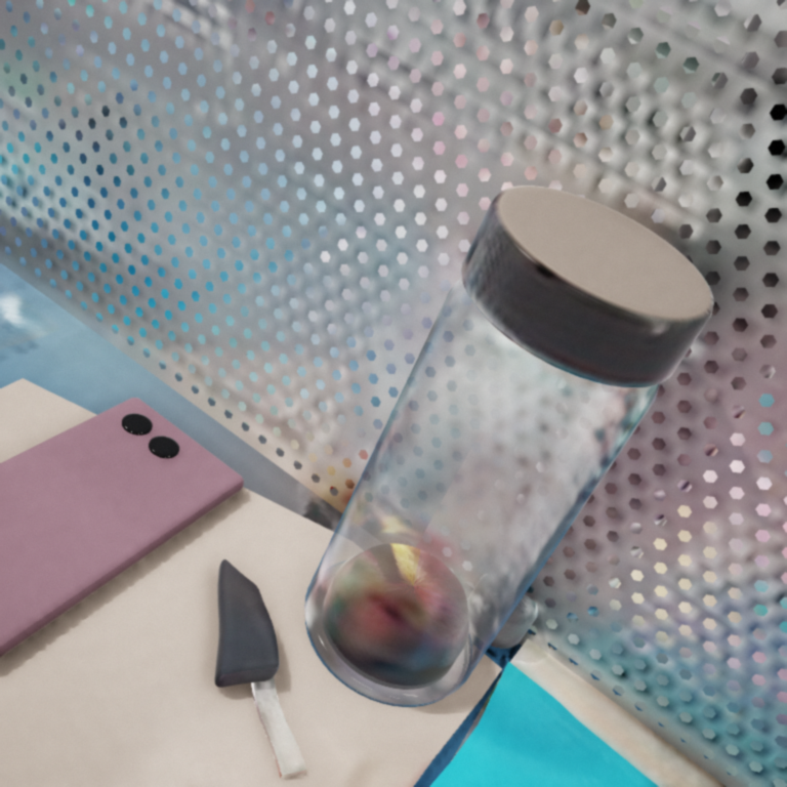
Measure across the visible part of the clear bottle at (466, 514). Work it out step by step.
Real span ≈ 7.4 cm
Edges: (368, 462), (548, 559)
Span in the image = √((548 - 368)² + (559 - 462)²) = 204 px
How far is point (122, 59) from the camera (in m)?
0.427
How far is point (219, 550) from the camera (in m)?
0.411
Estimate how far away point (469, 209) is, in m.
0.371
